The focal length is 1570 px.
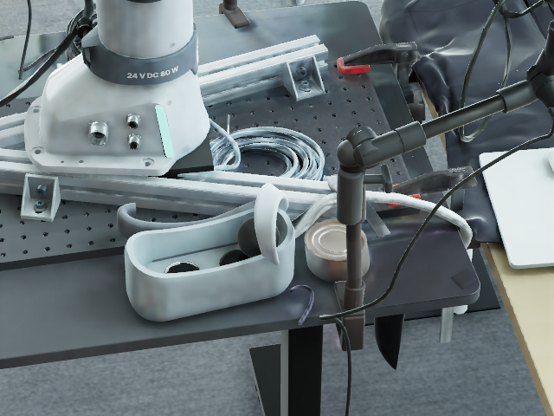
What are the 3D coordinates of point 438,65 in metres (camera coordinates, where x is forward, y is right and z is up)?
(2.103, 0.216, 0.191)

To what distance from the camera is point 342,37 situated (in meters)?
2.149

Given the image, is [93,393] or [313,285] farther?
[93,393]

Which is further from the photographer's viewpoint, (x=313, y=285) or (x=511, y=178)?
(x=511, y=178)

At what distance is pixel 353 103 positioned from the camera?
6.622 ft

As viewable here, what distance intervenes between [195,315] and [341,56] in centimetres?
51.9

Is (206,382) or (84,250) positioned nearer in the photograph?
(84,250)

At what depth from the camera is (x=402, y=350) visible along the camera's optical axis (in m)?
2.724

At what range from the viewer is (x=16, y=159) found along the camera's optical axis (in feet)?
6.161

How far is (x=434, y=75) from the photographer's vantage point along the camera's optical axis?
2.085m

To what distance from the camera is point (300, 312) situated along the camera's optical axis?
69.07 inches

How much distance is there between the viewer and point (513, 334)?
2.747 metres

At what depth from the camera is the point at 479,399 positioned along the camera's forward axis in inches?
103.75

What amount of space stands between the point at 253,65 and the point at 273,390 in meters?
0.701

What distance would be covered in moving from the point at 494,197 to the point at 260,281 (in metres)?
0.354

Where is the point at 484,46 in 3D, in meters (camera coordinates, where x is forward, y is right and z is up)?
(2.162, 0.285, 0.222)

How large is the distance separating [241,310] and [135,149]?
0.770ft
